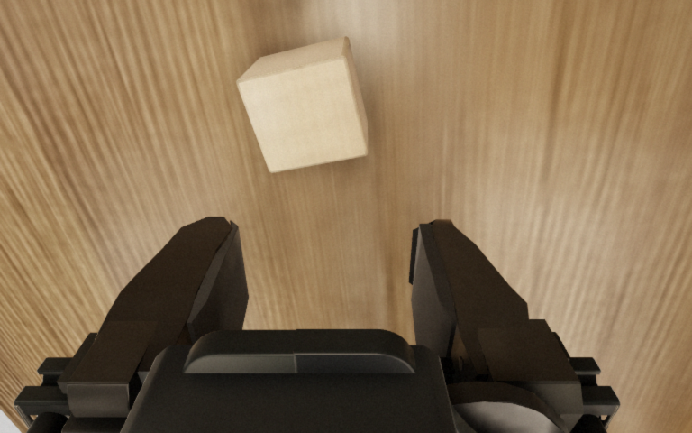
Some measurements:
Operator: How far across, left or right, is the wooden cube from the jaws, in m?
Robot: left by 0.012
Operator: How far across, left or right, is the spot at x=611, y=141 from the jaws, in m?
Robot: right by 0.100
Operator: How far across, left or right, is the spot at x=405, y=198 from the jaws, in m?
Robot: right by 0.028
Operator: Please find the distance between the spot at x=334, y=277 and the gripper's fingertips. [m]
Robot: 0.077
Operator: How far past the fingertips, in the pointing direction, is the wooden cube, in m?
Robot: 0.025
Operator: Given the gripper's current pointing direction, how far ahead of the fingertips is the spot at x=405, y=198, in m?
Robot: 0.054
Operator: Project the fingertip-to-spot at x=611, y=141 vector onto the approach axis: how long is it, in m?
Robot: 0.052
